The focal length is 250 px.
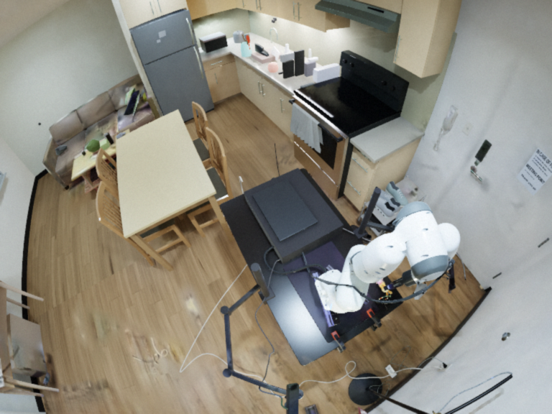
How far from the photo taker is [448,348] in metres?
1.433

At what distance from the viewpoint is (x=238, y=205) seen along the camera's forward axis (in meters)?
1.534

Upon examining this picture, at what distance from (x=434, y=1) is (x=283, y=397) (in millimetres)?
2823

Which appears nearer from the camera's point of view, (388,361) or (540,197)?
(540,197)

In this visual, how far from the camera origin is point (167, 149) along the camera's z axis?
204.8cm

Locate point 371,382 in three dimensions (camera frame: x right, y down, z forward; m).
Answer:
(0.743, 1.361, 1.526)

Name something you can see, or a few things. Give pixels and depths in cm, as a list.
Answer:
- laptop (284, 198): 141.0 cm
- black floor lamp (361, 394): 148.5 cm

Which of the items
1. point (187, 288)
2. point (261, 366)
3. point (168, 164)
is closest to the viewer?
point (261, 366)

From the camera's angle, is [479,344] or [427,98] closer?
[479,344]

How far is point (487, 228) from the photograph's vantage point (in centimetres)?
159.4

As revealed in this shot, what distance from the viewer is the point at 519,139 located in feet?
3.484

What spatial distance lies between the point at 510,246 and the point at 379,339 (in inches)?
52.96

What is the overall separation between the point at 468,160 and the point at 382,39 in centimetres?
121.7

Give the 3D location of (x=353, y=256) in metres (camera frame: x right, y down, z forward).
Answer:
(0.258, 0.165, 0.797)

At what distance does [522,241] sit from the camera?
1.279 m

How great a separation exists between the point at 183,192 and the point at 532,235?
8.741ft

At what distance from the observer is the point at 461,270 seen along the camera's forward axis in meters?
1.955

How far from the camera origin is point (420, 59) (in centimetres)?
121.6
